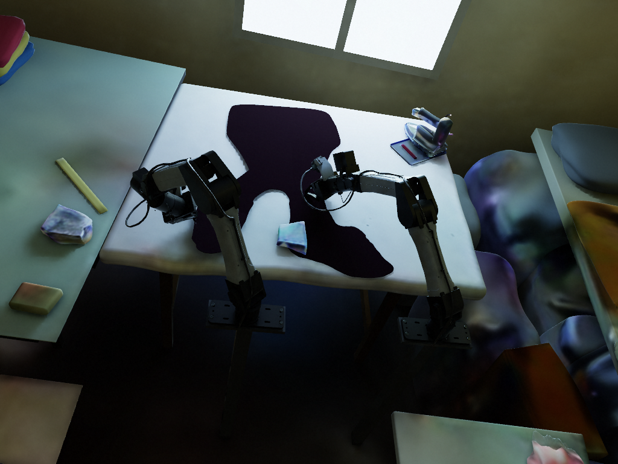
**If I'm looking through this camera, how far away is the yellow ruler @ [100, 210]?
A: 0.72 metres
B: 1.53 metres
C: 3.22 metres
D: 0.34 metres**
B

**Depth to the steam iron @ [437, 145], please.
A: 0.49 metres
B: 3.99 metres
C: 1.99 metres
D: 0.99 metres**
C

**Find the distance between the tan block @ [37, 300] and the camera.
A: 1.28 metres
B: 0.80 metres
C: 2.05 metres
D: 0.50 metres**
A

